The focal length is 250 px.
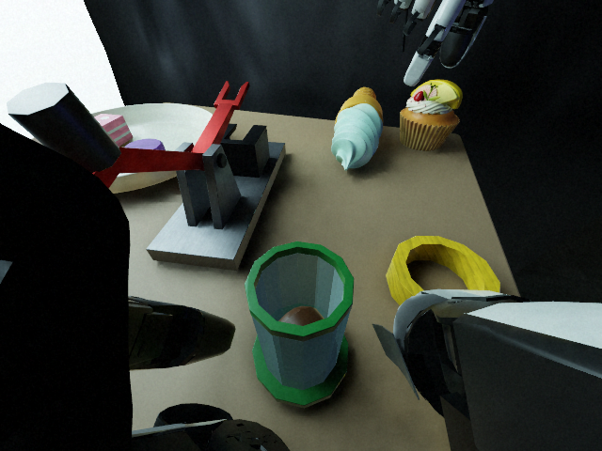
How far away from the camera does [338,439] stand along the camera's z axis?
0.362 ft

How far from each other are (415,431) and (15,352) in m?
0.146

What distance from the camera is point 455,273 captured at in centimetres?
17.4

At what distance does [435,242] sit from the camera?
170 millimetres

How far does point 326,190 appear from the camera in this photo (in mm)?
247

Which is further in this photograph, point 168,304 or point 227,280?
point 227,280

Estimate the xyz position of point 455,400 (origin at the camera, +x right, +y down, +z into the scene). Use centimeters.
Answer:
(3.0, 3.4, 4.8)

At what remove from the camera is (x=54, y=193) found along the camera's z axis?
0.017 m

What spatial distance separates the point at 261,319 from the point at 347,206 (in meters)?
0.166

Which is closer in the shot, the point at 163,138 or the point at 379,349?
the point at 379,349

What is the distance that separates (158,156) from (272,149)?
0.167m

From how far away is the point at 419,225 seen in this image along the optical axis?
0.209m

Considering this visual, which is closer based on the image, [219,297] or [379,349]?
[379,349]

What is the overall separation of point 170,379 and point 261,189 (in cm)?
15.1

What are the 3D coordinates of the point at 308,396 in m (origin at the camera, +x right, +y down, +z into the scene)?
(0.004, 0.080, 0.116)

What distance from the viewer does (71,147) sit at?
8.3cm

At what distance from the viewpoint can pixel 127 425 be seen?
0.041ft
